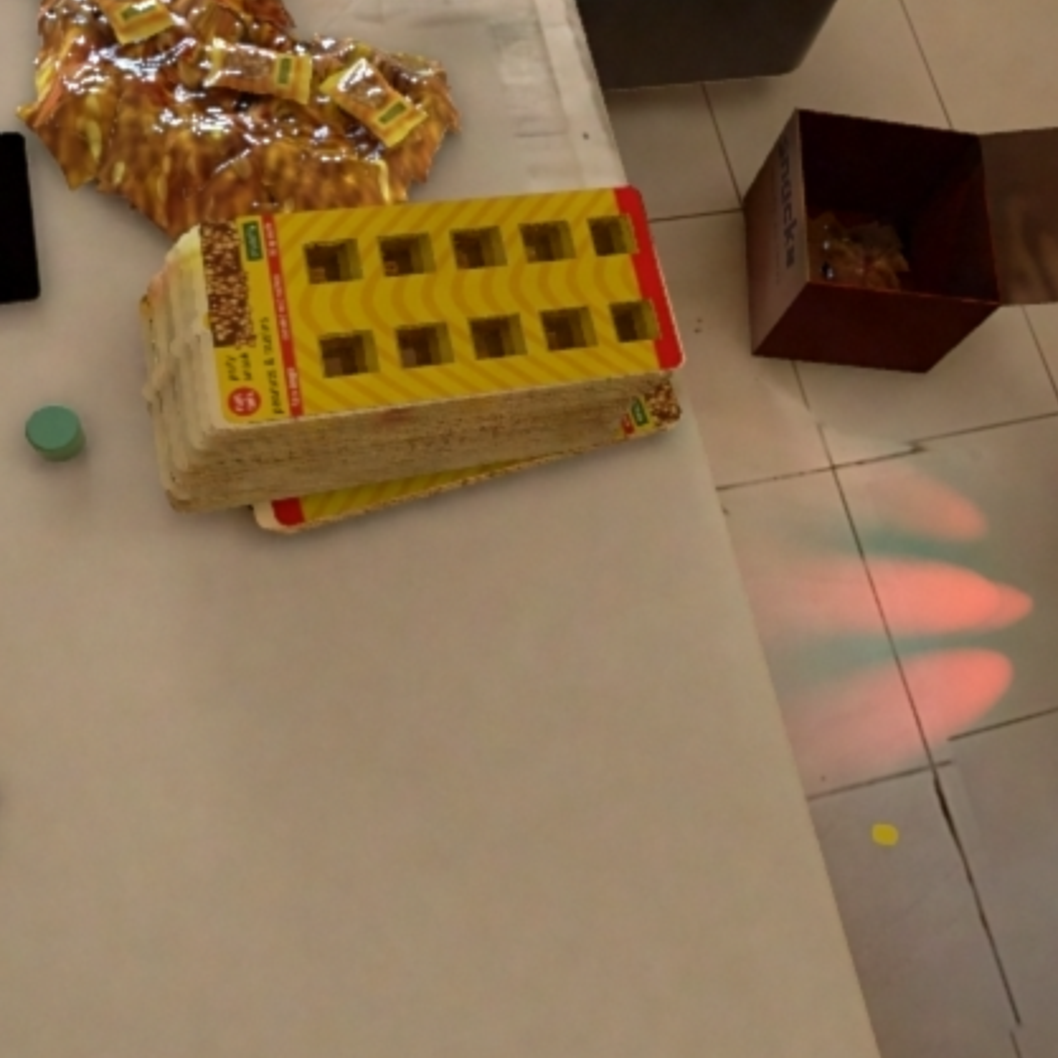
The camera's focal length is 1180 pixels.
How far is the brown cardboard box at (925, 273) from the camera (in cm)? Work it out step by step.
Actual size ~ 39.0 cm
Opposite edges: (919, 372), (934, 127)
Apparent size = sqrt((934 - 919)**2 + (372 - 127)**2) = 245 px
Distance from the camera = focal length * actual size / apparent size = 1180 * 39.0 / 245 = 187.8 cm
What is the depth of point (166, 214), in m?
0.955
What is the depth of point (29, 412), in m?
0.891
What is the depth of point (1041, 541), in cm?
189.4
